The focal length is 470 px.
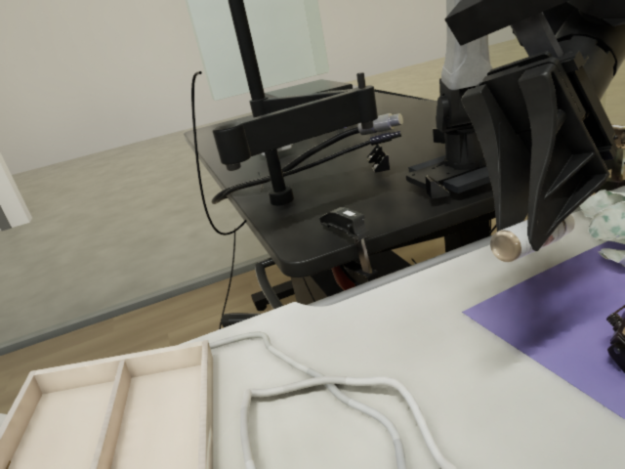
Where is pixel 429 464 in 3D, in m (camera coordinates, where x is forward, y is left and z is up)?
(0.359, -0.089, -0.176)

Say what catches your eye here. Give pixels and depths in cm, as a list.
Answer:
- small bottle [502,242]: 34.0 cm
- white cable [369,409]: 40.8 cm

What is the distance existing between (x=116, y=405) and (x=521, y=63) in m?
0.452

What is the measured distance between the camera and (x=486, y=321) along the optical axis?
490 millimetres

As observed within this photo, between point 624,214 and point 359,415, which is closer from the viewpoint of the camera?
point 359,415

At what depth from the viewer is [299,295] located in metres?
1.366

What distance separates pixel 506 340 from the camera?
0.460m

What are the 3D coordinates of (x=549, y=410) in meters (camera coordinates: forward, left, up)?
(0.382, -0.193, -0.143)

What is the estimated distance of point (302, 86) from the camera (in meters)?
1.505

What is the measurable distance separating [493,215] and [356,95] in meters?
0.324

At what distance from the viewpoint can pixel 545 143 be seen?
0.323 meters

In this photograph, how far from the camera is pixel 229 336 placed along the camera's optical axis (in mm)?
557

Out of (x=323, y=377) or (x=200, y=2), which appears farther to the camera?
(x=200, y=2)

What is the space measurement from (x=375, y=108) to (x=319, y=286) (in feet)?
1.706

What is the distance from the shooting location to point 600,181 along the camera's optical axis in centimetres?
34.2

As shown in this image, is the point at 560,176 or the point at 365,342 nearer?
the point at 560,176

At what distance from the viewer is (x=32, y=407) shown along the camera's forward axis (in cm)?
46.7

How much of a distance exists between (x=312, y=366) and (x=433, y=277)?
0.660 feet
